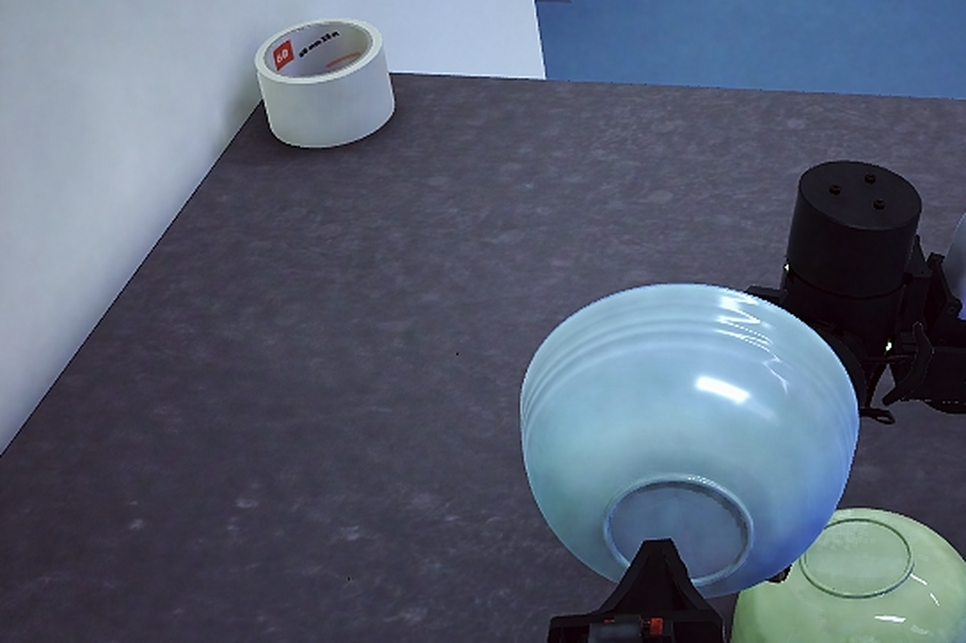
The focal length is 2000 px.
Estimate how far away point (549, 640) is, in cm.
69.0
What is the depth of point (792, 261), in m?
1.008
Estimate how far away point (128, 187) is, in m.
1.505
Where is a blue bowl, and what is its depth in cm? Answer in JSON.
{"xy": [649, 389], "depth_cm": 80.0}
